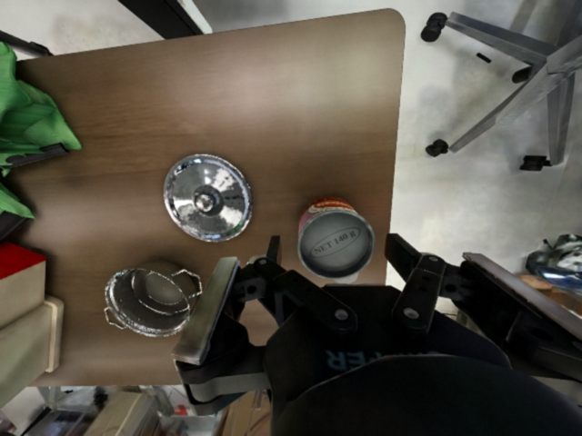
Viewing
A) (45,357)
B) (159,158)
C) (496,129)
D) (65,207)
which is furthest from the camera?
(496,129)

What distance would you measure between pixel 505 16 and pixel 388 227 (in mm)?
1074

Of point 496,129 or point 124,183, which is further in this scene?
point 496,129

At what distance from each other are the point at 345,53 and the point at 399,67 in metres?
0.049

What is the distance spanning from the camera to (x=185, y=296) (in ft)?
0.738

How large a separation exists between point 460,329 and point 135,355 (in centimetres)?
41.8

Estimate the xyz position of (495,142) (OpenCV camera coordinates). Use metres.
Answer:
(0.850, -0.316, 0.811)

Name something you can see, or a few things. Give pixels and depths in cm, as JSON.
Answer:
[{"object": "metal pot", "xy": [165, 302], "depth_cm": 26.3}, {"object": "silver pot lid", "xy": [218, 212], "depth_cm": 21.6}]

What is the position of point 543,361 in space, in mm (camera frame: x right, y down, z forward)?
(83, 47, 64)

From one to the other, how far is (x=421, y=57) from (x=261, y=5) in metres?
0.624

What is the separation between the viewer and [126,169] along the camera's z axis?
0.684ft

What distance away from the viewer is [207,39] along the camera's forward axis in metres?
0.169

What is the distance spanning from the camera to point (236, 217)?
0.219 meters

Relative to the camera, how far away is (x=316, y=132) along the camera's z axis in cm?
18.9

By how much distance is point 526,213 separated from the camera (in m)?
0.896

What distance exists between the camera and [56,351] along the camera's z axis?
29.7 centimetres

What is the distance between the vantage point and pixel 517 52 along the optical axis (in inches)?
23.68

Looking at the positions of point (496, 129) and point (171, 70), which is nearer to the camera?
point (171, 70)
